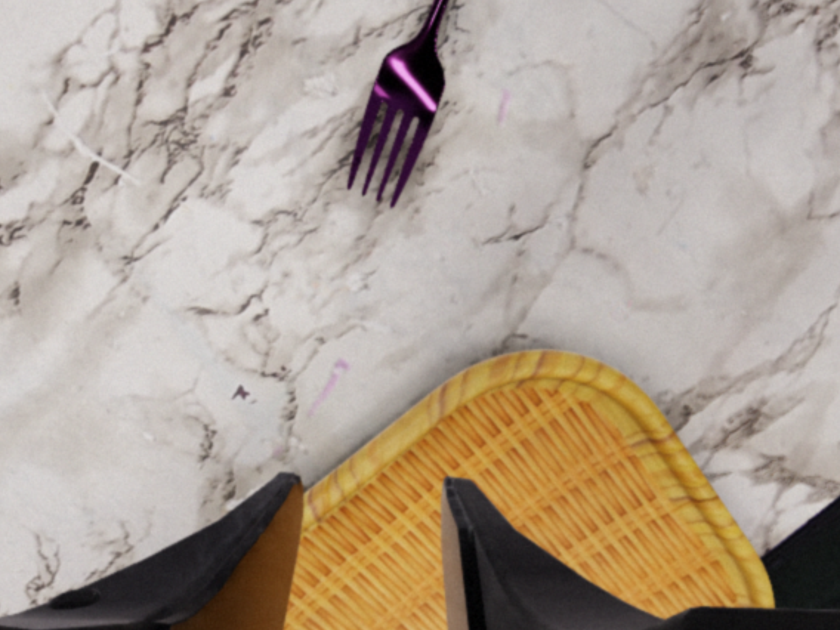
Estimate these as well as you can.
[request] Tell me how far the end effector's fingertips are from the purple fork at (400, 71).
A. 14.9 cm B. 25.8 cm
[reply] A. 14.9 cm
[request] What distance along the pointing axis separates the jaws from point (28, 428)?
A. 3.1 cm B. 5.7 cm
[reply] B. 5.7 cm
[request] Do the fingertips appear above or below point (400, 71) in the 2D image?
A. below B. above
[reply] A. below
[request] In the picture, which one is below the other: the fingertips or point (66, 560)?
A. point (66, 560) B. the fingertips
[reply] A. point (66, 560)
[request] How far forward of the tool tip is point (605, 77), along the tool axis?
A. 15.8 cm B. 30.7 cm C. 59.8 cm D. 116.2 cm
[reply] A. 15.8 cm
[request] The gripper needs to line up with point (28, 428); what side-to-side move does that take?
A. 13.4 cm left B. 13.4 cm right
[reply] A. 13.4 cm left
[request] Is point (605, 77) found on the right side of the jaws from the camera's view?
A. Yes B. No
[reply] A. Yes
